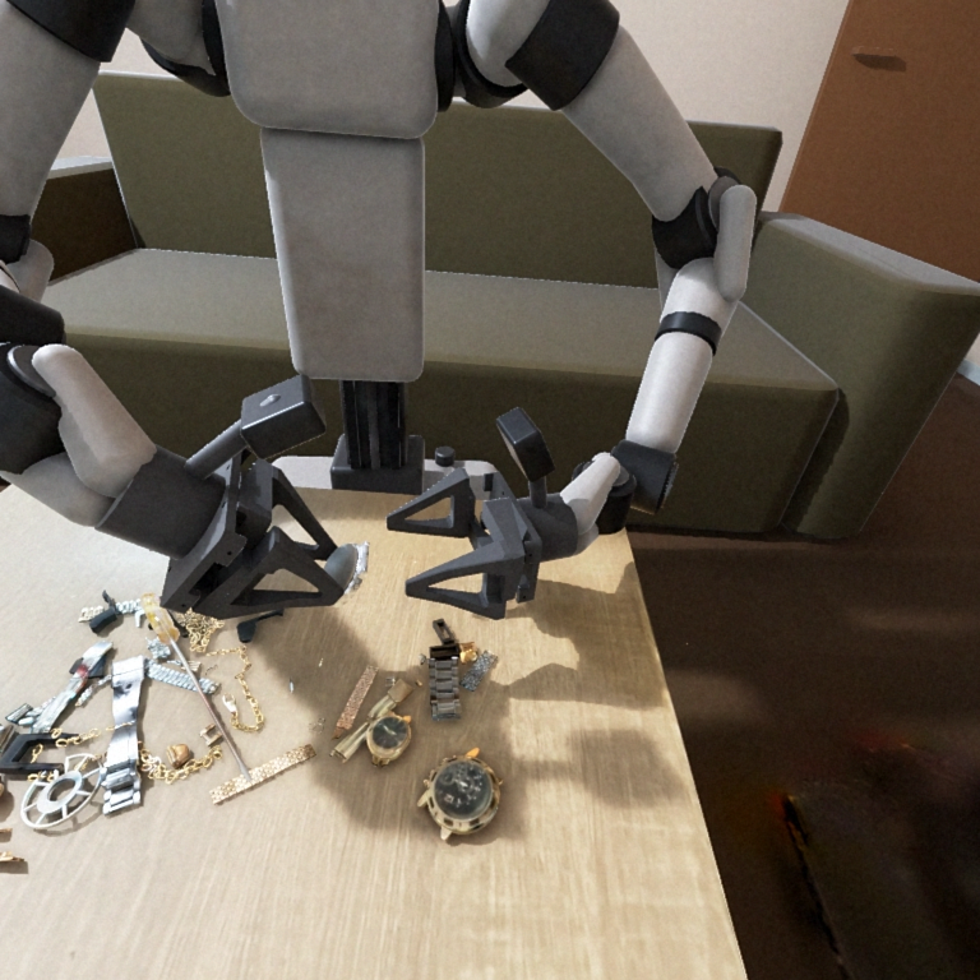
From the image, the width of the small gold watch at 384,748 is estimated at 3.1 cm.
